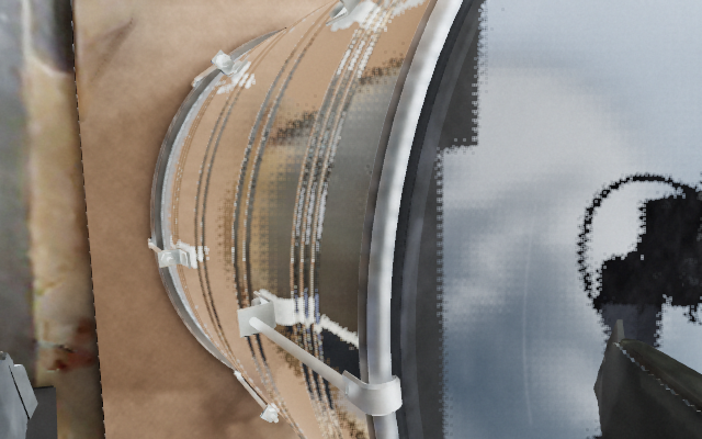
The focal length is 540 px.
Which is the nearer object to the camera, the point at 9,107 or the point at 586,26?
the point at 586,26

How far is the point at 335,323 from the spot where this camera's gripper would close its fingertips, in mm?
135

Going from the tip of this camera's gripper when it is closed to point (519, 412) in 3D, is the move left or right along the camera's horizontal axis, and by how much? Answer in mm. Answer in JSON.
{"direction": "right", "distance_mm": 69}

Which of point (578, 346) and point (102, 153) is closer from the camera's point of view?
point (578, 346)

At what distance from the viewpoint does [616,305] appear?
22.7cm

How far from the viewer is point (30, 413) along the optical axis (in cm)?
8.6

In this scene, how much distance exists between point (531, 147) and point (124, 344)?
492mm

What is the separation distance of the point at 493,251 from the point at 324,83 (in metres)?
0.123

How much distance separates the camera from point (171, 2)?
553 millimetres

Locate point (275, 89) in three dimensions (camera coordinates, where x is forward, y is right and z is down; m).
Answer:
(0.328, -0.045, -0.078)

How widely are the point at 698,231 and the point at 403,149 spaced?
6.57 inches

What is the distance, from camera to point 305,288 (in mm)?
240

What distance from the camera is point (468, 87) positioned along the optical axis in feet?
0.591

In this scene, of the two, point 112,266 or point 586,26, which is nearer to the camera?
point 586,26

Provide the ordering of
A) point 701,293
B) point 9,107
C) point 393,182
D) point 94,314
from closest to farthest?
point 393,182, point 701,293, point 9,107, point 94,314

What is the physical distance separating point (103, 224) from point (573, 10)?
477 millimetres

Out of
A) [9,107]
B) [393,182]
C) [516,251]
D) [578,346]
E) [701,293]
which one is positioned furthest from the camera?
[9,107]

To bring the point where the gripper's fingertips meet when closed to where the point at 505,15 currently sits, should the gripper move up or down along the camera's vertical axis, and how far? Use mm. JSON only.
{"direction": "up", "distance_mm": 93}

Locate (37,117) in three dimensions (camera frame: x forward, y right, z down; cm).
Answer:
(51.6, -29.7, -9.6)

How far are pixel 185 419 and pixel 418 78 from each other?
1.755 ft

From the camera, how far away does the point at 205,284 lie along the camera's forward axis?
414mm

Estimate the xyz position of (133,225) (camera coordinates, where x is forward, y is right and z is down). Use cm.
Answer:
(55.2, -22.1, 0.6)

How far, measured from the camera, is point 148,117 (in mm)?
551

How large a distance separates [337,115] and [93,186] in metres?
0.384

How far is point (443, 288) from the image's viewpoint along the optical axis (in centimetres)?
18.1

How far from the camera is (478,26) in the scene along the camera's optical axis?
18.0 cm

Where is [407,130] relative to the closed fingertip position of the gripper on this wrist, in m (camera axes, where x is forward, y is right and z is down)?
(0.089, 0.023, -0.052)
